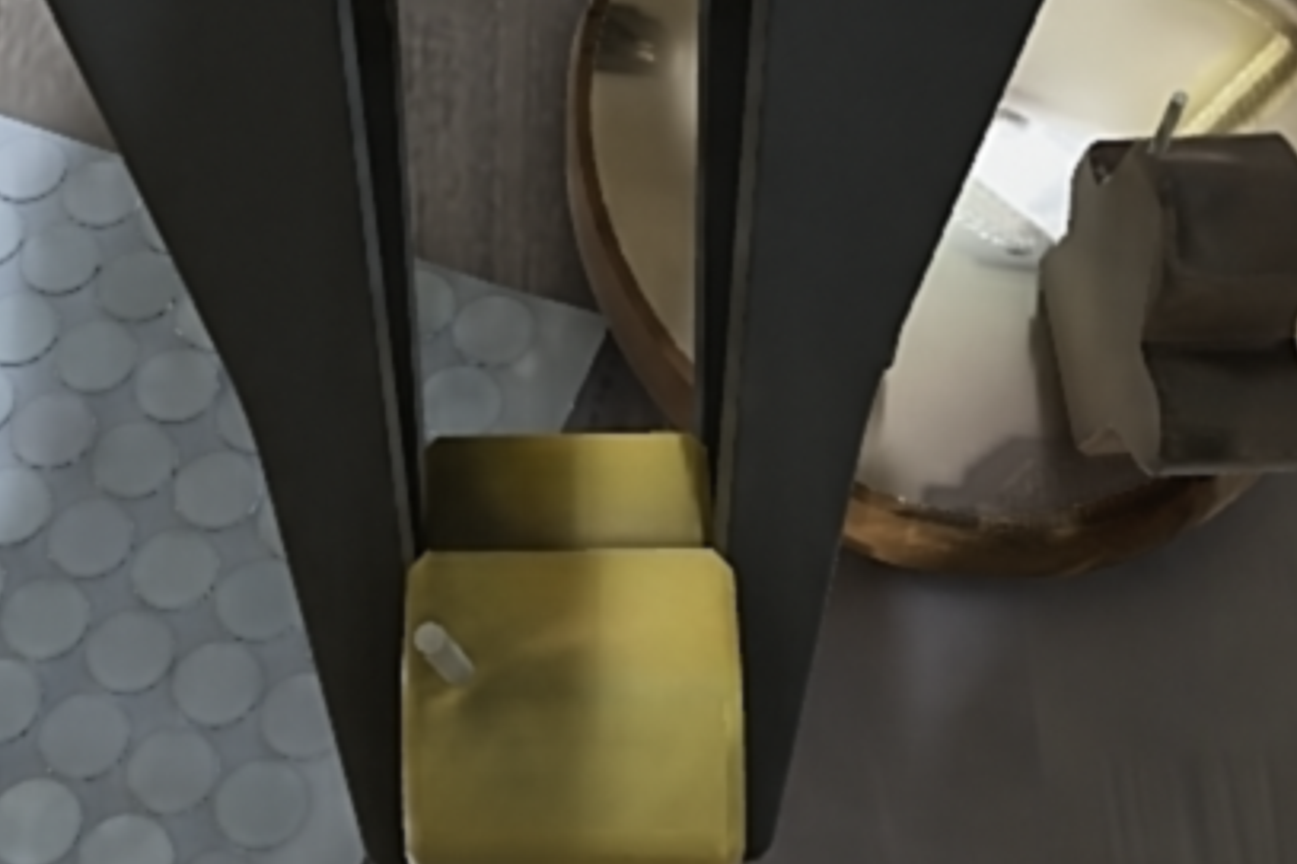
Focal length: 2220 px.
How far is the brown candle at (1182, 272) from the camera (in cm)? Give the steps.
Actual span: about 3.9 cm
Edge pixels: (1182, 90), (1182, 474)
Span in the image = 474 - 90 = 384 px
Depth = focal length * actual span / span in the image = 2220 * 3.9 / 384 = 22.5 cm
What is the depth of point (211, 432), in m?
0.271
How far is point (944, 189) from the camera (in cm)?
12.3
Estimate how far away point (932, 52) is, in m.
0.120
